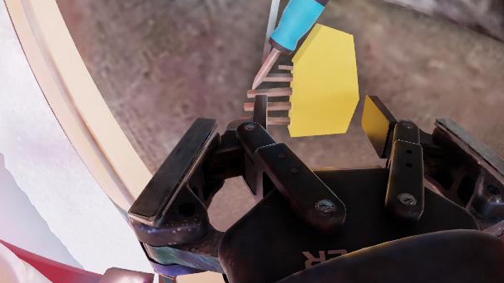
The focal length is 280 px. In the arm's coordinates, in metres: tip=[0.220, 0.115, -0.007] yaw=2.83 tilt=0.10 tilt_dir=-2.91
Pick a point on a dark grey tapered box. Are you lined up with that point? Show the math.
Dark grey tapered box: at (496, 0)
Spot straight below the gripper: (312, 100)
Error right in the picture: about 0.136 m
Error up in the picture: about 0.080 m
Picture right, in the arm's axes = (cos(yaw), sin(yaw)) = (cos(2.83), sin(2.83)) = (-0.952, 0.307)
Picture up, in the arm's axes = (-sin(yaw), cos(yaw)) = (-0.307, -0.952)
Move = error right * picture right + error up * picture up = 0.136 * (-0.952, 0.307) + 0.080 * (-0.307, -0.952) = (-0.154, -0.034) m
Goal = tip + move = (0.220, 0.115) + (-0.154, -0.034) = (0.066, 0.081) m
Length of the move = sqrt((-0.154)^2 + (-0.034)^2) = 0.158 m
Lined up (within 0.02 m)? 0.158 >= 0.02, so no
